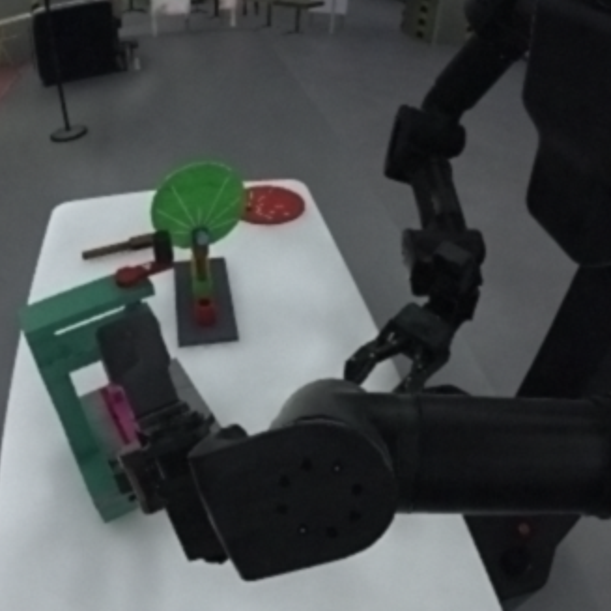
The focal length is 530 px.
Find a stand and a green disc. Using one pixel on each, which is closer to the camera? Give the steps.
Stand: at (210, 312), depth ≈ 80.9 cm
Green disc: at (174, 210), depth ≈ 73.1 cm
Comparison: 73.1 < 80.9
Closer: green disc
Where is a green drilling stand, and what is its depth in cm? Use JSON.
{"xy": [71, 307], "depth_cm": 45.4}
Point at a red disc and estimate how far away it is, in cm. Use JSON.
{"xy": [290, 206], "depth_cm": 111.3}
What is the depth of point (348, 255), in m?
2.36
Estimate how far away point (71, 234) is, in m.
1.01
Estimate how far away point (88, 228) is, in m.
1.02
